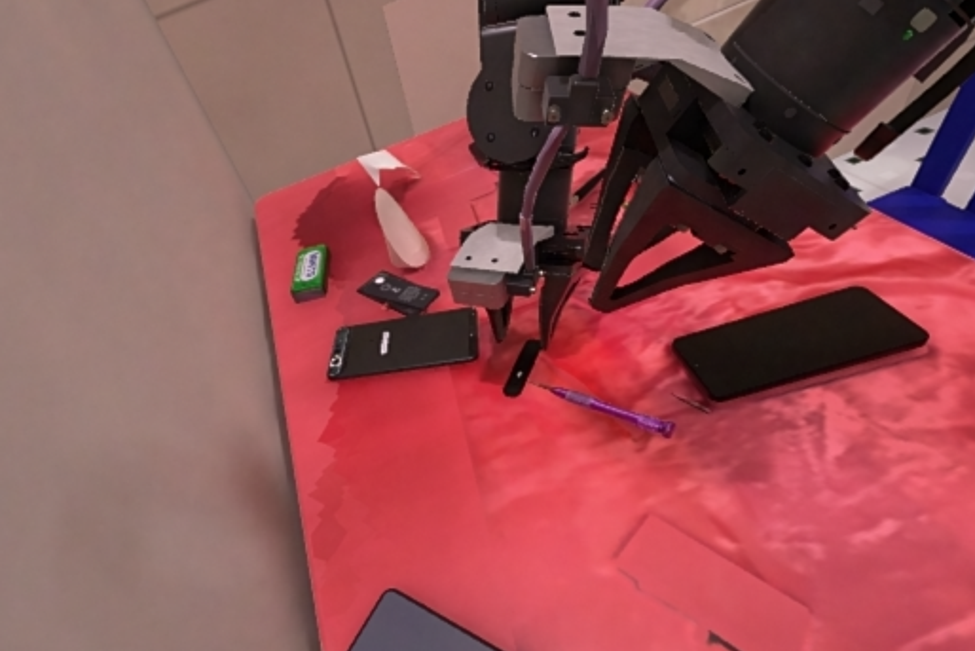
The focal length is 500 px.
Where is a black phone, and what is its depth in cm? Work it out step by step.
Pixel: (818, 344)
Edge pixels: (688, 371), (900, 312)
Span in the image = √((900 - 688)² + (371 - 312)²) = 220 px
True span ≈ 16.3 cm
Distance = focal length · true span / span in the image = 500 · 16.3 / 220 = 37.0 cm
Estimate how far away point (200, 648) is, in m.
0.243
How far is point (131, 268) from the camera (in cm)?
33.3
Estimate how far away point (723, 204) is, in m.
0.189
